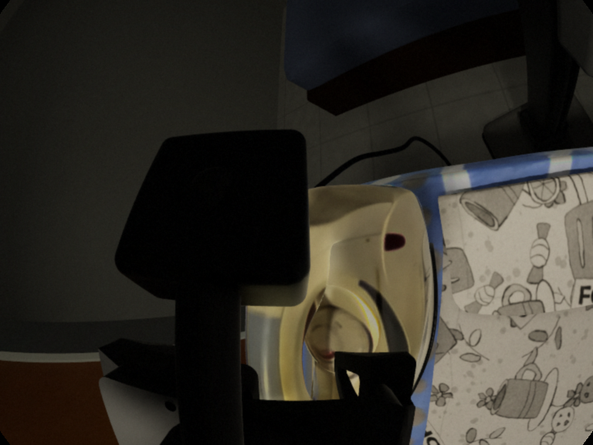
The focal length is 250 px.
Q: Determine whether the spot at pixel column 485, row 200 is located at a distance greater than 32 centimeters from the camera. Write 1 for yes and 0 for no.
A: 0
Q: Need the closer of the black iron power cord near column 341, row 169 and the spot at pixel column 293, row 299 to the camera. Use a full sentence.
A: Of the two, the black iron power cord near column 341, row 169 and the spot at pixel column 293, row 299, the one nearest the camera is the spot at pixel column 293, row 299.
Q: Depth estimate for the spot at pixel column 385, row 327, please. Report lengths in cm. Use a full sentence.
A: The spot at pixel column 385, row 327 is at a depth of 15 centimeters.
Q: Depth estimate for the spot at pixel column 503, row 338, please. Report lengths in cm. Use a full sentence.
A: In this image, the depth of the spot at pixel column 503, row 338 is roughly 13 centimeters.
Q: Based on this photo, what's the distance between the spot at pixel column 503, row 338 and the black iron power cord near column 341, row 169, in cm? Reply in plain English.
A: Straight-line distance, the spot at pixel column 503, row 338 to the black iron power cord near column 341, row 169: 21 centimeters.
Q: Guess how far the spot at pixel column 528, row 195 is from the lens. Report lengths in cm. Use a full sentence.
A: In this image, the depth of the spot at pixel column 528, row 195 is roughly 12 centimeters.
